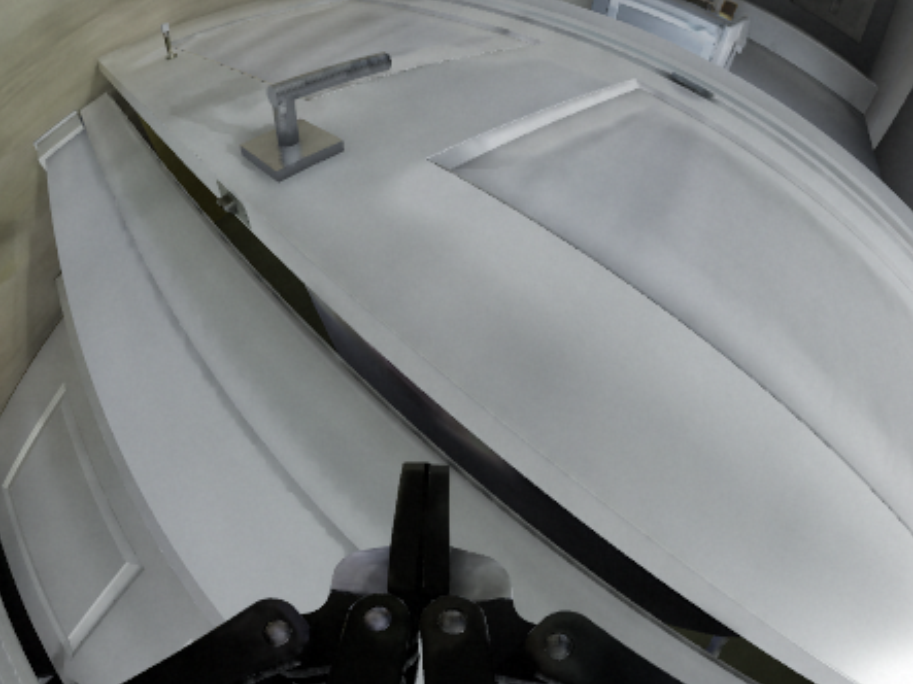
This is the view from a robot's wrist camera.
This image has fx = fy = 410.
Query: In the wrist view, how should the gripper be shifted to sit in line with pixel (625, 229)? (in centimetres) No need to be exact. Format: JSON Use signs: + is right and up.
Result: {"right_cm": 14, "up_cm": 2}
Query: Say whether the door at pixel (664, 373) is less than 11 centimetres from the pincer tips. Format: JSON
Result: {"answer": false}
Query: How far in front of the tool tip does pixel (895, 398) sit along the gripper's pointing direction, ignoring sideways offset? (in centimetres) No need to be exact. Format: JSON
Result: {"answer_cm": 9}
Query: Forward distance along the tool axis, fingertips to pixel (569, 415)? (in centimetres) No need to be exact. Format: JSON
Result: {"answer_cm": 8}
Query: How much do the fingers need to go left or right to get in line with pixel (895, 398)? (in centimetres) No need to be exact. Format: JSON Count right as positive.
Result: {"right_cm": 43}
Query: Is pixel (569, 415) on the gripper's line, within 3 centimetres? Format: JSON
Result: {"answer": false}
